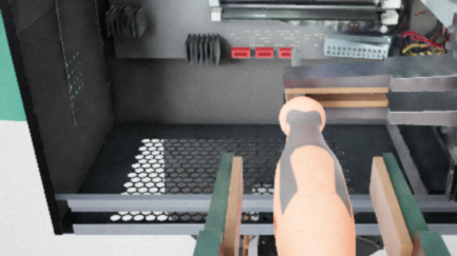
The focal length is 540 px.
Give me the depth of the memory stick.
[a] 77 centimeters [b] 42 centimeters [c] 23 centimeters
b
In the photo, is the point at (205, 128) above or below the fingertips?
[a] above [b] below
a
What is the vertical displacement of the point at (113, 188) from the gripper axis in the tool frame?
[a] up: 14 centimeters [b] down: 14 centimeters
b
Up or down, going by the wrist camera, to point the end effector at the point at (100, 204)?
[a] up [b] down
b
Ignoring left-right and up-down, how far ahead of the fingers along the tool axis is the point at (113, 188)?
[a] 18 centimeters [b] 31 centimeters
a
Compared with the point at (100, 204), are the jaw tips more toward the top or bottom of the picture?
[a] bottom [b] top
b
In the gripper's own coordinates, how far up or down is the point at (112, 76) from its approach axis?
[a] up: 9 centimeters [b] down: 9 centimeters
b
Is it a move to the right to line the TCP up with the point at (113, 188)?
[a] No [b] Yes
a
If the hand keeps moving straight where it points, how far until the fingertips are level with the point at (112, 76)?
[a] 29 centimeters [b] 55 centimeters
a
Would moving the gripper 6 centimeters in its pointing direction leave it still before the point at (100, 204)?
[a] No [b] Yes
b
